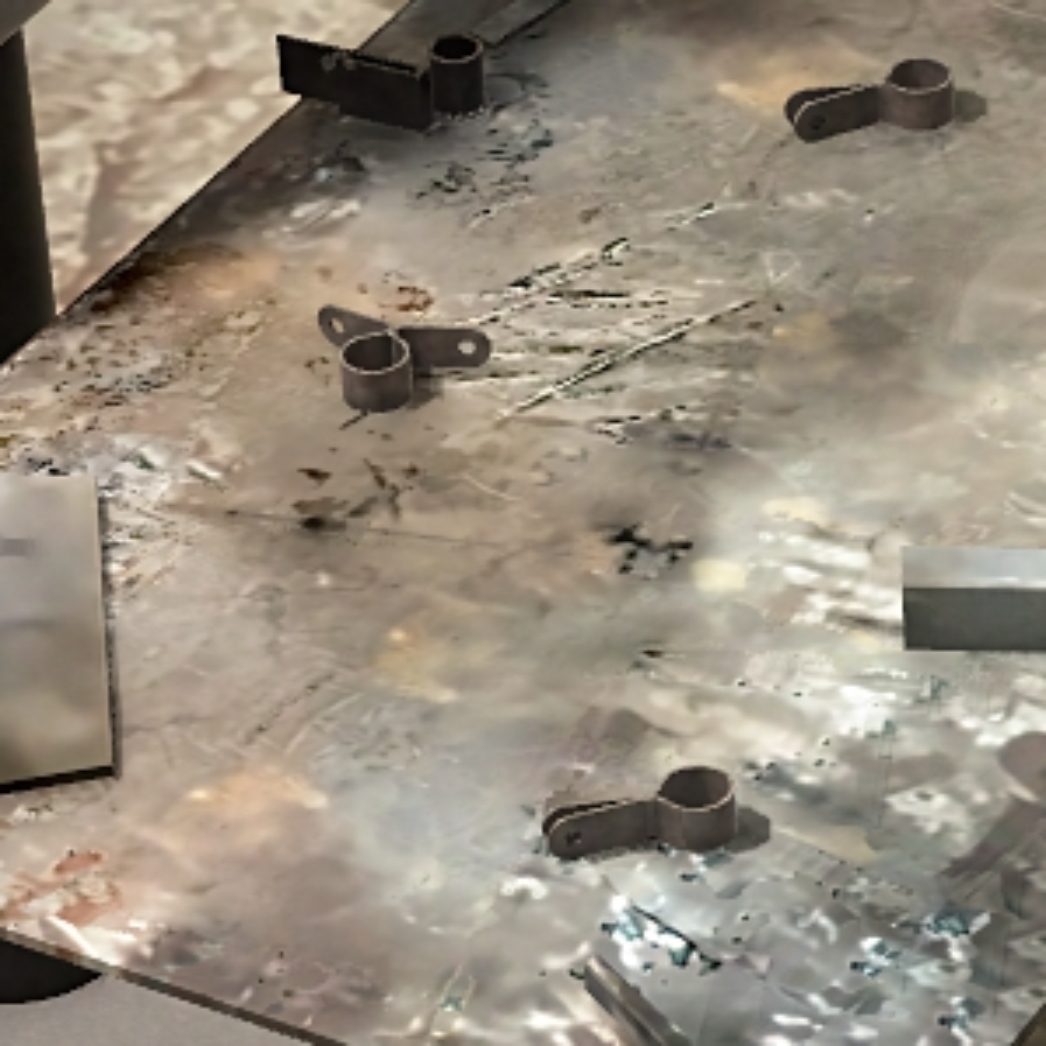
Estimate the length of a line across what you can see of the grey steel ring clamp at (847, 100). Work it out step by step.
True size ~ 9.4 cm
Endpoints: (783, 107), (954, 90)
Apparent size = sqrt((954 - 783)**2 + (107 - 90)**2) = 172 px
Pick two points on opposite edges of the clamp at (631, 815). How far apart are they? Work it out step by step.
True size ~ 9.2 cm
Endpoints: (543, 825), (734, 804)
Apparent size = sqrt((734 - 543)**2 + (825 - 804)**2) = 192 px
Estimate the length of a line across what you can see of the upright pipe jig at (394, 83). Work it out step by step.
True size ~ 12.0 cm
Endpoints: (279, 83), (486, 83)
Apparent size = 486 - 279 = 207 px
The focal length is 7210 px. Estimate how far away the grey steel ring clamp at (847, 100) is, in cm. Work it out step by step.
Distance = focal length * true size / apparent size = 7210 * 9.4 / 172 = 394.0 cm
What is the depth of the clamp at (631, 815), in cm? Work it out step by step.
Distance = focal length * true size / apparent size = 7210 * 9.2 / 192 = 345.5 cm
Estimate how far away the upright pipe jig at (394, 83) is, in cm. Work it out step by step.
Distance = focal length * true size / apparent size = 7210 * 12.0 / 207 = 418.0 cm
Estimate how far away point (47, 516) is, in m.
3.675
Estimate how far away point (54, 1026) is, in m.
4.205
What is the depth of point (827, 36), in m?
4.030
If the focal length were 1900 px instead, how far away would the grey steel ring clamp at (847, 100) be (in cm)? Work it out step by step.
Distance = focal length * true size / apparent size = 1900 * 9.4 / 172 = 103.8 cm
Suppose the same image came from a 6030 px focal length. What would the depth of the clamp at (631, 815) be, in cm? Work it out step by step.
Distance = focal length * true size / apparent size = 6030 * 9.2 / 192 = 288.9 cm
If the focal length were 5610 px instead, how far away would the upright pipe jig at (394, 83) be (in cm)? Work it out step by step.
Distance = focal length * true size / apparent size = 5610 * 12.0 / 207 = 325.2 cm
